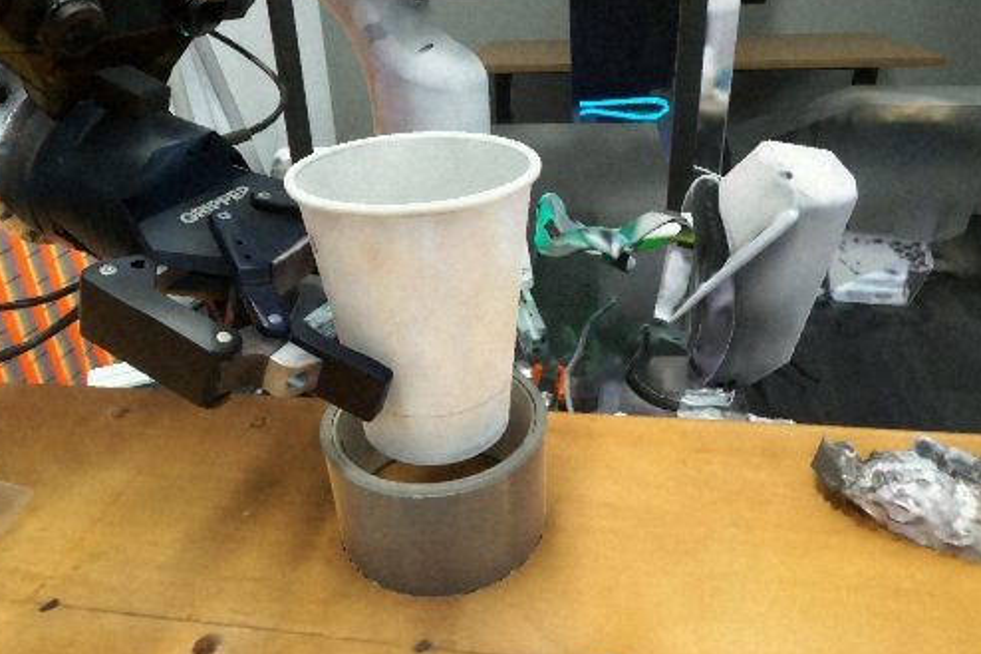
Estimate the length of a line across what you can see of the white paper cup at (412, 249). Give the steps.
Physical size: about 12.9 cm
Edge pixels: (412, 133), (412, 462)
Size in pixels = 462 - 133 = 329 px
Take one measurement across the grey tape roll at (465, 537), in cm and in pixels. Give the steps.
Physical size: about 8.2 cm
Edge pixels: (337, 511), (545, 470)
Size in pixels = sqrt((545 - 337)^2 + (511 - 470)^2) = 212 px
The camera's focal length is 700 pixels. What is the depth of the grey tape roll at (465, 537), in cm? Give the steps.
Distance from the camera = focal length * physical size / size in pixels = 700 * 8.2 / 212 = 27.1 cm
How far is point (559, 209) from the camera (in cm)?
66.2
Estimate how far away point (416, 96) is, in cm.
60.6
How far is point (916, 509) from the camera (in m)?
0.274
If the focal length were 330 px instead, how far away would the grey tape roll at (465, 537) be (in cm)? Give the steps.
Distance from the camera = focal length * physical size / size in pixels = 330 * 8.2 / 212 = 12.8 cm
